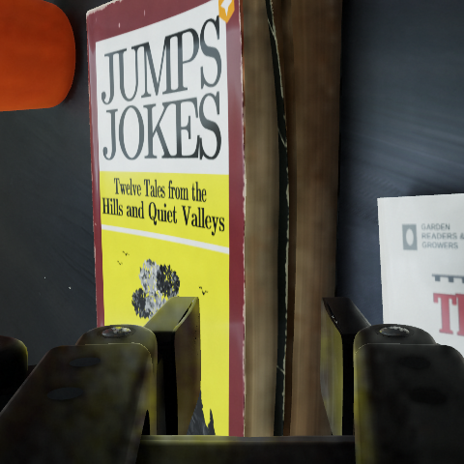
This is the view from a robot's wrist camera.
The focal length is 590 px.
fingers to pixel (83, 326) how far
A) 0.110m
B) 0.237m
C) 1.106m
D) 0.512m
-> B
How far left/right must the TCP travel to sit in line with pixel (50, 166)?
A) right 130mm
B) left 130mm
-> B
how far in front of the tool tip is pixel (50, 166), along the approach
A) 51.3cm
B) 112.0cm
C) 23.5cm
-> C
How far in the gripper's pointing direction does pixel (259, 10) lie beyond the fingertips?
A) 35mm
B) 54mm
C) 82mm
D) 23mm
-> A
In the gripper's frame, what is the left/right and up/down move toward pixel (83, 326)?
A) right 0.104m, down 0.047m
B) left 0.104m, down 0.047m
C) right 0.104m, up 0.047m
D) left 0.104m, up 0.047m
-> B
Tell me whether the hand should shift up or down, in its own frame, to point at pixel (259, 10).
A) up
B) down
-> A
